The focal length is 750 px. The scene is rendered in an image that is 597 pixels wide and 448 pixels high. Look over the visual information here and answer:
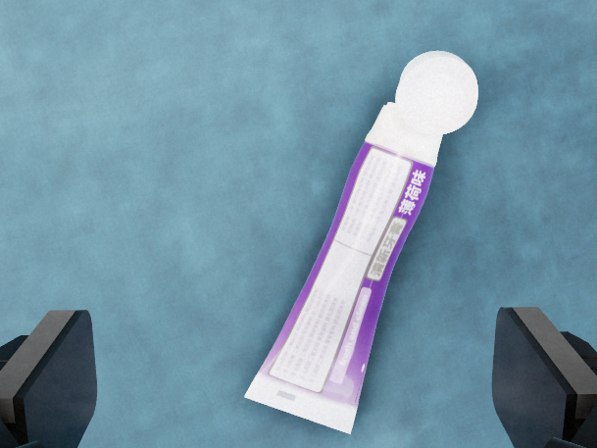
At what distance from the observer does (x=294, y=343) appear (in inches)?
13.27

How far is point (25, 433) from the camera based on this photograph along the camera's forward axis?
0.111 meters

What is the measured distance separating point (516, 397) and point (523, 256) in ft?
0.780

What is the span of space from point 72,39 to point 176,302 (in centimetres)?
12.9

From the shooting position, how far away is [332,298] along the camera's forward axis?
12.89 inches

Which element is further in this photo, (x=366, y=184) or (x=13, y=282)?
(x=13, y=282)

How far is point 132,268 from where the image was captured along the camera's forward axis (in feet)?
1.150

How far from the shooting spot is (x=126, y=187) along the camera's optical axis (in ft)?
1.137

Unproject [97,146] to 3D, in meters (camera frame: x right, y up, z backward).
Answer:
(-0.092, 0.035, -0.344)

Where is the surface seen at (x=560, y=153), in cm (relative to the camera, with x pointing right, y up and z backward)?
(12.4, 3.3, -35.7)

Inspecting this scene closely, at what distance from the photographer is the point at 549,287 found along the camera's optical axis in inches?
14.31

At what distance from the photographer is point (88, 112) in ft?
1.122

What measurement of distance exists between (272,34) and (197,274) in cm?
11.6

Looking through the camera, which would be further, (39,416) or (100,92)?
(100,92)

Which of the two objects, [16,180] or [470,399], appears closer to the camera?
[16,180]

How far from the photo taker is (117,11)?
33.8 cm

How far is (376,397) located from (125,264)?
0.446 feet
